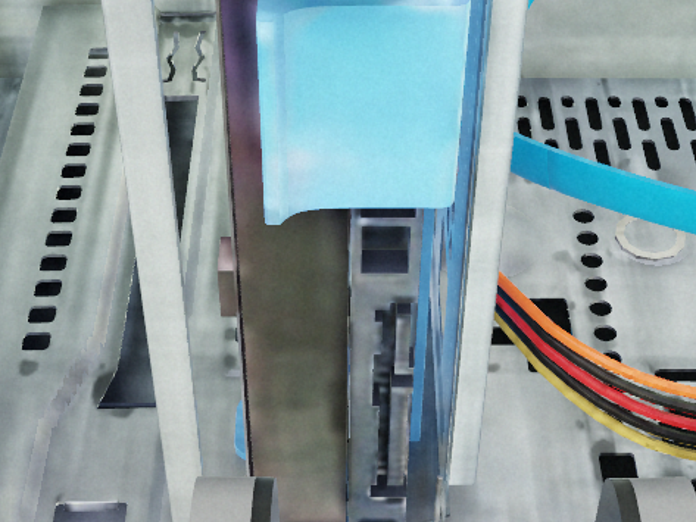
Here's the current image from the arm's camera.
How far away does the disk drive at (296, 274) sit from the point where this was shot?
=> approximately 16.6cm
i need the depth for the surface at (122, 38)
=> approximately 14.0cm
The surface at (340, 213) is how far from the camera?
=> approximately 16.0cm
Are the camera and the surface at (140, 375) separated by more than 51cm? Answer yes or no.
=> no
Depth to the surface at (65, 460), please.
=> approximately 22.3cm
